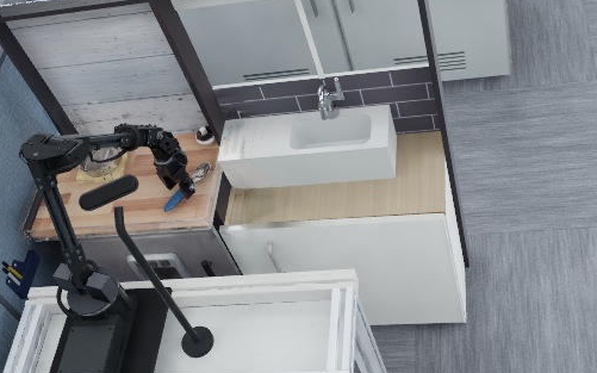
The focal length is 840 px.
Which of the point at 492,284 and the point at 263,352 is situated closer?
the point at 263,352

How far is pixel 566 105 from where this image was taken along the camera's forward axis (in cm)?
230.4

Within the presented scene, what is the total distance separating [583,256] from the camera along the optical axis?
2008mm

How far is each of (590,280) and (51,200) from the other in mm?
1260

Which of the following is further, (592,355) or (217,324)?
(592,355)

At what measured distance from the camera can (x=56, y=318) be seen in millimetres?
1672

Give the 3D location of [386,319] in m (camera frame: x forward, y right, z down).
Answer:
(1.975, 0.208, 0.314)

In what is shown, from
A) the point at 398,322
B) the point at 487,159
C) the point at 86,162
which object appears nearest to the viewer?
the point at 86,162

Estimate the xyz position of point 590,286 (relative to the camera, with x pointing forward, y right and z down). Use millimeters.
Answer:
(1956, 685, 235)

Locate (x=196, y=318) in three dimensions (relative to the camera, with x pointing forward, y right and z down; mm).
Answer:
(1590, -194, 250)

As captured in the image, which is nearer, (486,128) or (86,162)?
(86,162)

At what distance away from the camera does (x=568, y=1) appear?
255.0cm

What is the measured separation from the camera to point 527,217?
83.24 inches

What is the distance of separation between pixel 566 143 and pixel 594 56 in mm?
335

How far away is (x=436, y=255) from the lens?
1.735 m

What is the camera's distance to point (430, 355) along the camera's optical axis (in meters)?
1.950

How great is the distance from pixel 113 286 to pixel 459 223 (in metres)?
0.833

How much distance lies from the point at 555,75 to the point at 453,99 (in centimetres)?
29.7

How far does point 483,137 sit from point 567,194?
0.297 metres

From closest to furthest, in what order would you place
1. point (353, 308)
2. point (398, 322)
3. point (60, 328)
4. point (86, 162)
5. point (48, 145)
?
point (48, 145) < point (353, 308) < point (60, 328) < point (86, 162) < point (398, 322)

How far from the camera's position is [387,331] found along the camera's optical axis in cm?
201.6

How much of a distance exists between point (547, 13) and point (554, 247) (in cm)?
85.2

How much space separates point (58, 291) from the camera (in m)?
1.529
